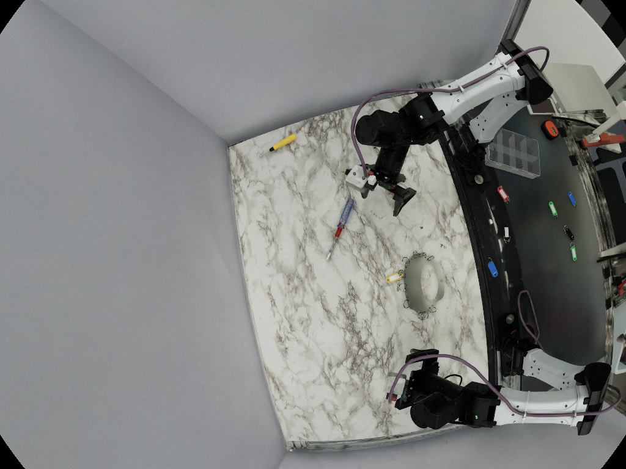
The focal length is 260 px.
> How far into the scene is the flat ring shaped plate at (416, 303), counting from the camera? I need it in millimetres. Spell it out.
six hundred sixty-four millimetres
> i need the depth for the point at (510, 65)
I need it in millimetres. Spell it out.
two hundred sixty-nine millimetres
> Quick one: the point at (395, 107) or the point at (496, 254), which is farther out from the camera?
the point at (395, 107)
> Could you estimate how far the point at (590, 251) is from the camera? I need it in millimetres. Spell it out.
five hundred fourteen millimetres
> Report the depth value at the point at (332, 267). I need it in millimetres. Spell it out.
seven hundred forty millimetres
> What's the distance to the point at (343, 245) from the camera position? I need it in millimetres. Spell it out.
seven hundred forty millimetres
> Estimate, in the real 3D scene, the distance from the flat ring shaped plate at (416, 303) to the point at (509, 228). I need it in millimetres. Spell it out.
three hundred seventy-five millimetres
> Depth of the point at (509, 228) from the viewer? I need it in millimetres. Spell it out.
six hundred seventeen millimetres
